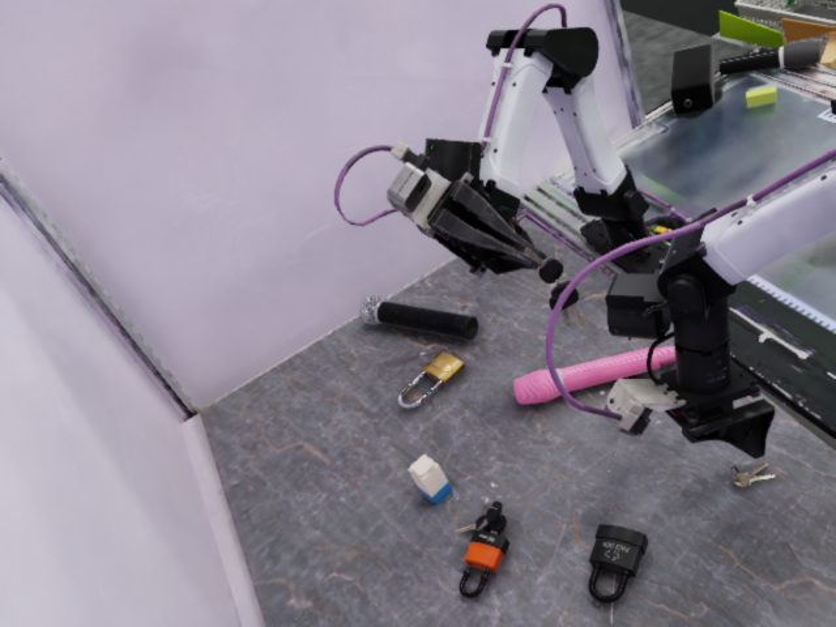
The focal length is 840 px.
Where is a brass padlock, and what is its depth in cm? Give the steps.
Position in the image: (450, 367)
Opposite edges: (401, 406), (454, 357)
Size in the image = sqrt((454 - 401)^2 + (406 - 357)^2) = 72 px
Real size: about 11.4 cm
Distance = focal length * real size / size in the image = 840 * 11.4 / 72 = 133.0 cm
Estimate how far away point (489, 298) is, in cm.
142.9
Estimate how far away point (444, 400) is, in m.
1.286
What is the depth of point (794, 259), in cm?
123.2
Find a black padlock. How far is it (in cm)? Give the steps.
Position in the image: (611, 541)
Opposite edges: (604, 603), (624, 527)
Size in the image = sqrt((624 - 604)^2 + (603 - 527)^2) = 79 px
Real size: about 8.9 cm
Distance = focal length * real size / size in the image = 840 * 8.9 / 79 = 94.6 cm
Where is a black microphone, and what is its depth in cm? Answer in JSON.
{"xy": [455, 325], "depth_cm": 135.3}
